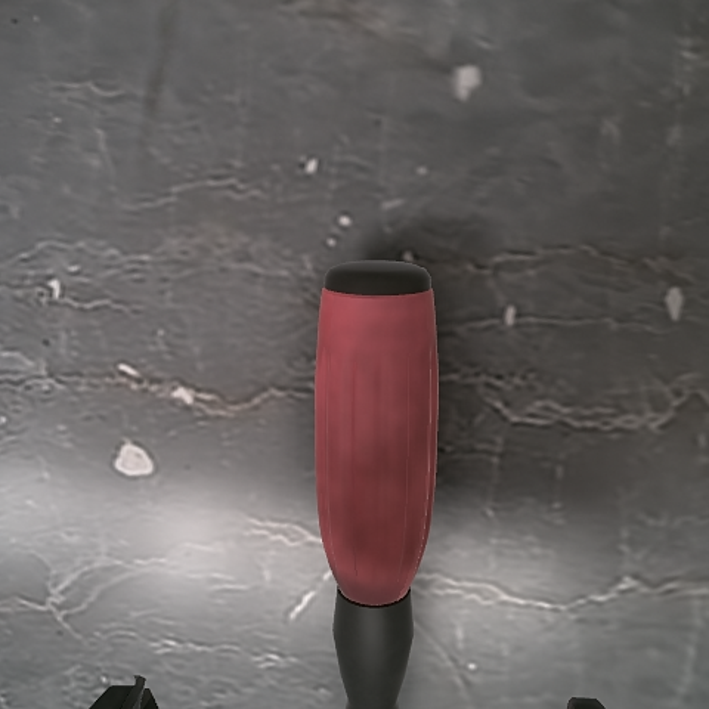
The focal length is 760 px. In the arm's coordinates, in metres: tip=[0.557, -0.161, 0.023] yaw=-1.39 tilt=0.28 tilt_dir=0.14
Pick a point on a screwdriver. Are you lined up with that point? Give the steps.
Screwdriver: pixel (355, 405)
Where the gripper would land: (346, 572)
Gap right in the picture ≈ 0.001 m
Gap up in the picture ≈ 0.033 m
Picture right, in the arm's axes = (cos(yaw), sin(yaw)) = (cos(-1.39), sin(-1.39)) = (0.180, -0.984)
Picture up, in the arm's axes = (-sin(yaw), cos(yaw)) = (0.984, 0.180)
Move = gap right × picture right + gap up × picture up = 0.001 × (0.180, -0.984) + 0.033 × (0.984, 0.180) = (0.033, 0.005) m
New position = tip + move = (0.557, -0.161) + (0.033, 0.005) = (0.590, -0.156) m
Length of the move = √(0.033² + 0.005²) = 0.033 m
Lined up (within 0.02 m)? 0.033 ≥ 0.02, so no
